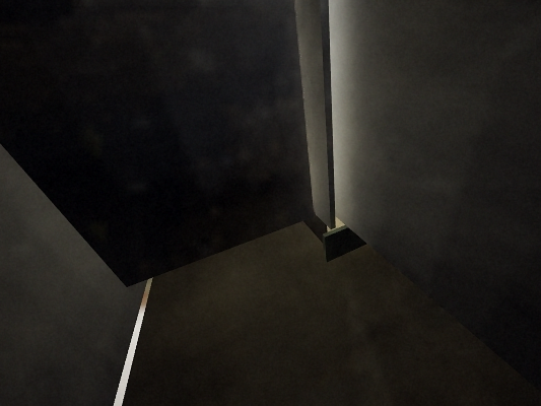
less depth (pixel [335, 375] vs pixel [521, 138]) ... pixel [521, 138]
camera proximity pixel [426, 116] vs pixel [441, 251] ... pixel [426, 116]
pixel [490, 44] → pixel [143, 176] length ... 60 centimetres
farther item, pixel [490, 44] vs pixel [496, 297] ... pixel [496, 297]
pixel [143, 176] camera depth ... 48 centimetres
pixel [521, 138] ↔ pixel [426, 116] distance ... 11 centimetres
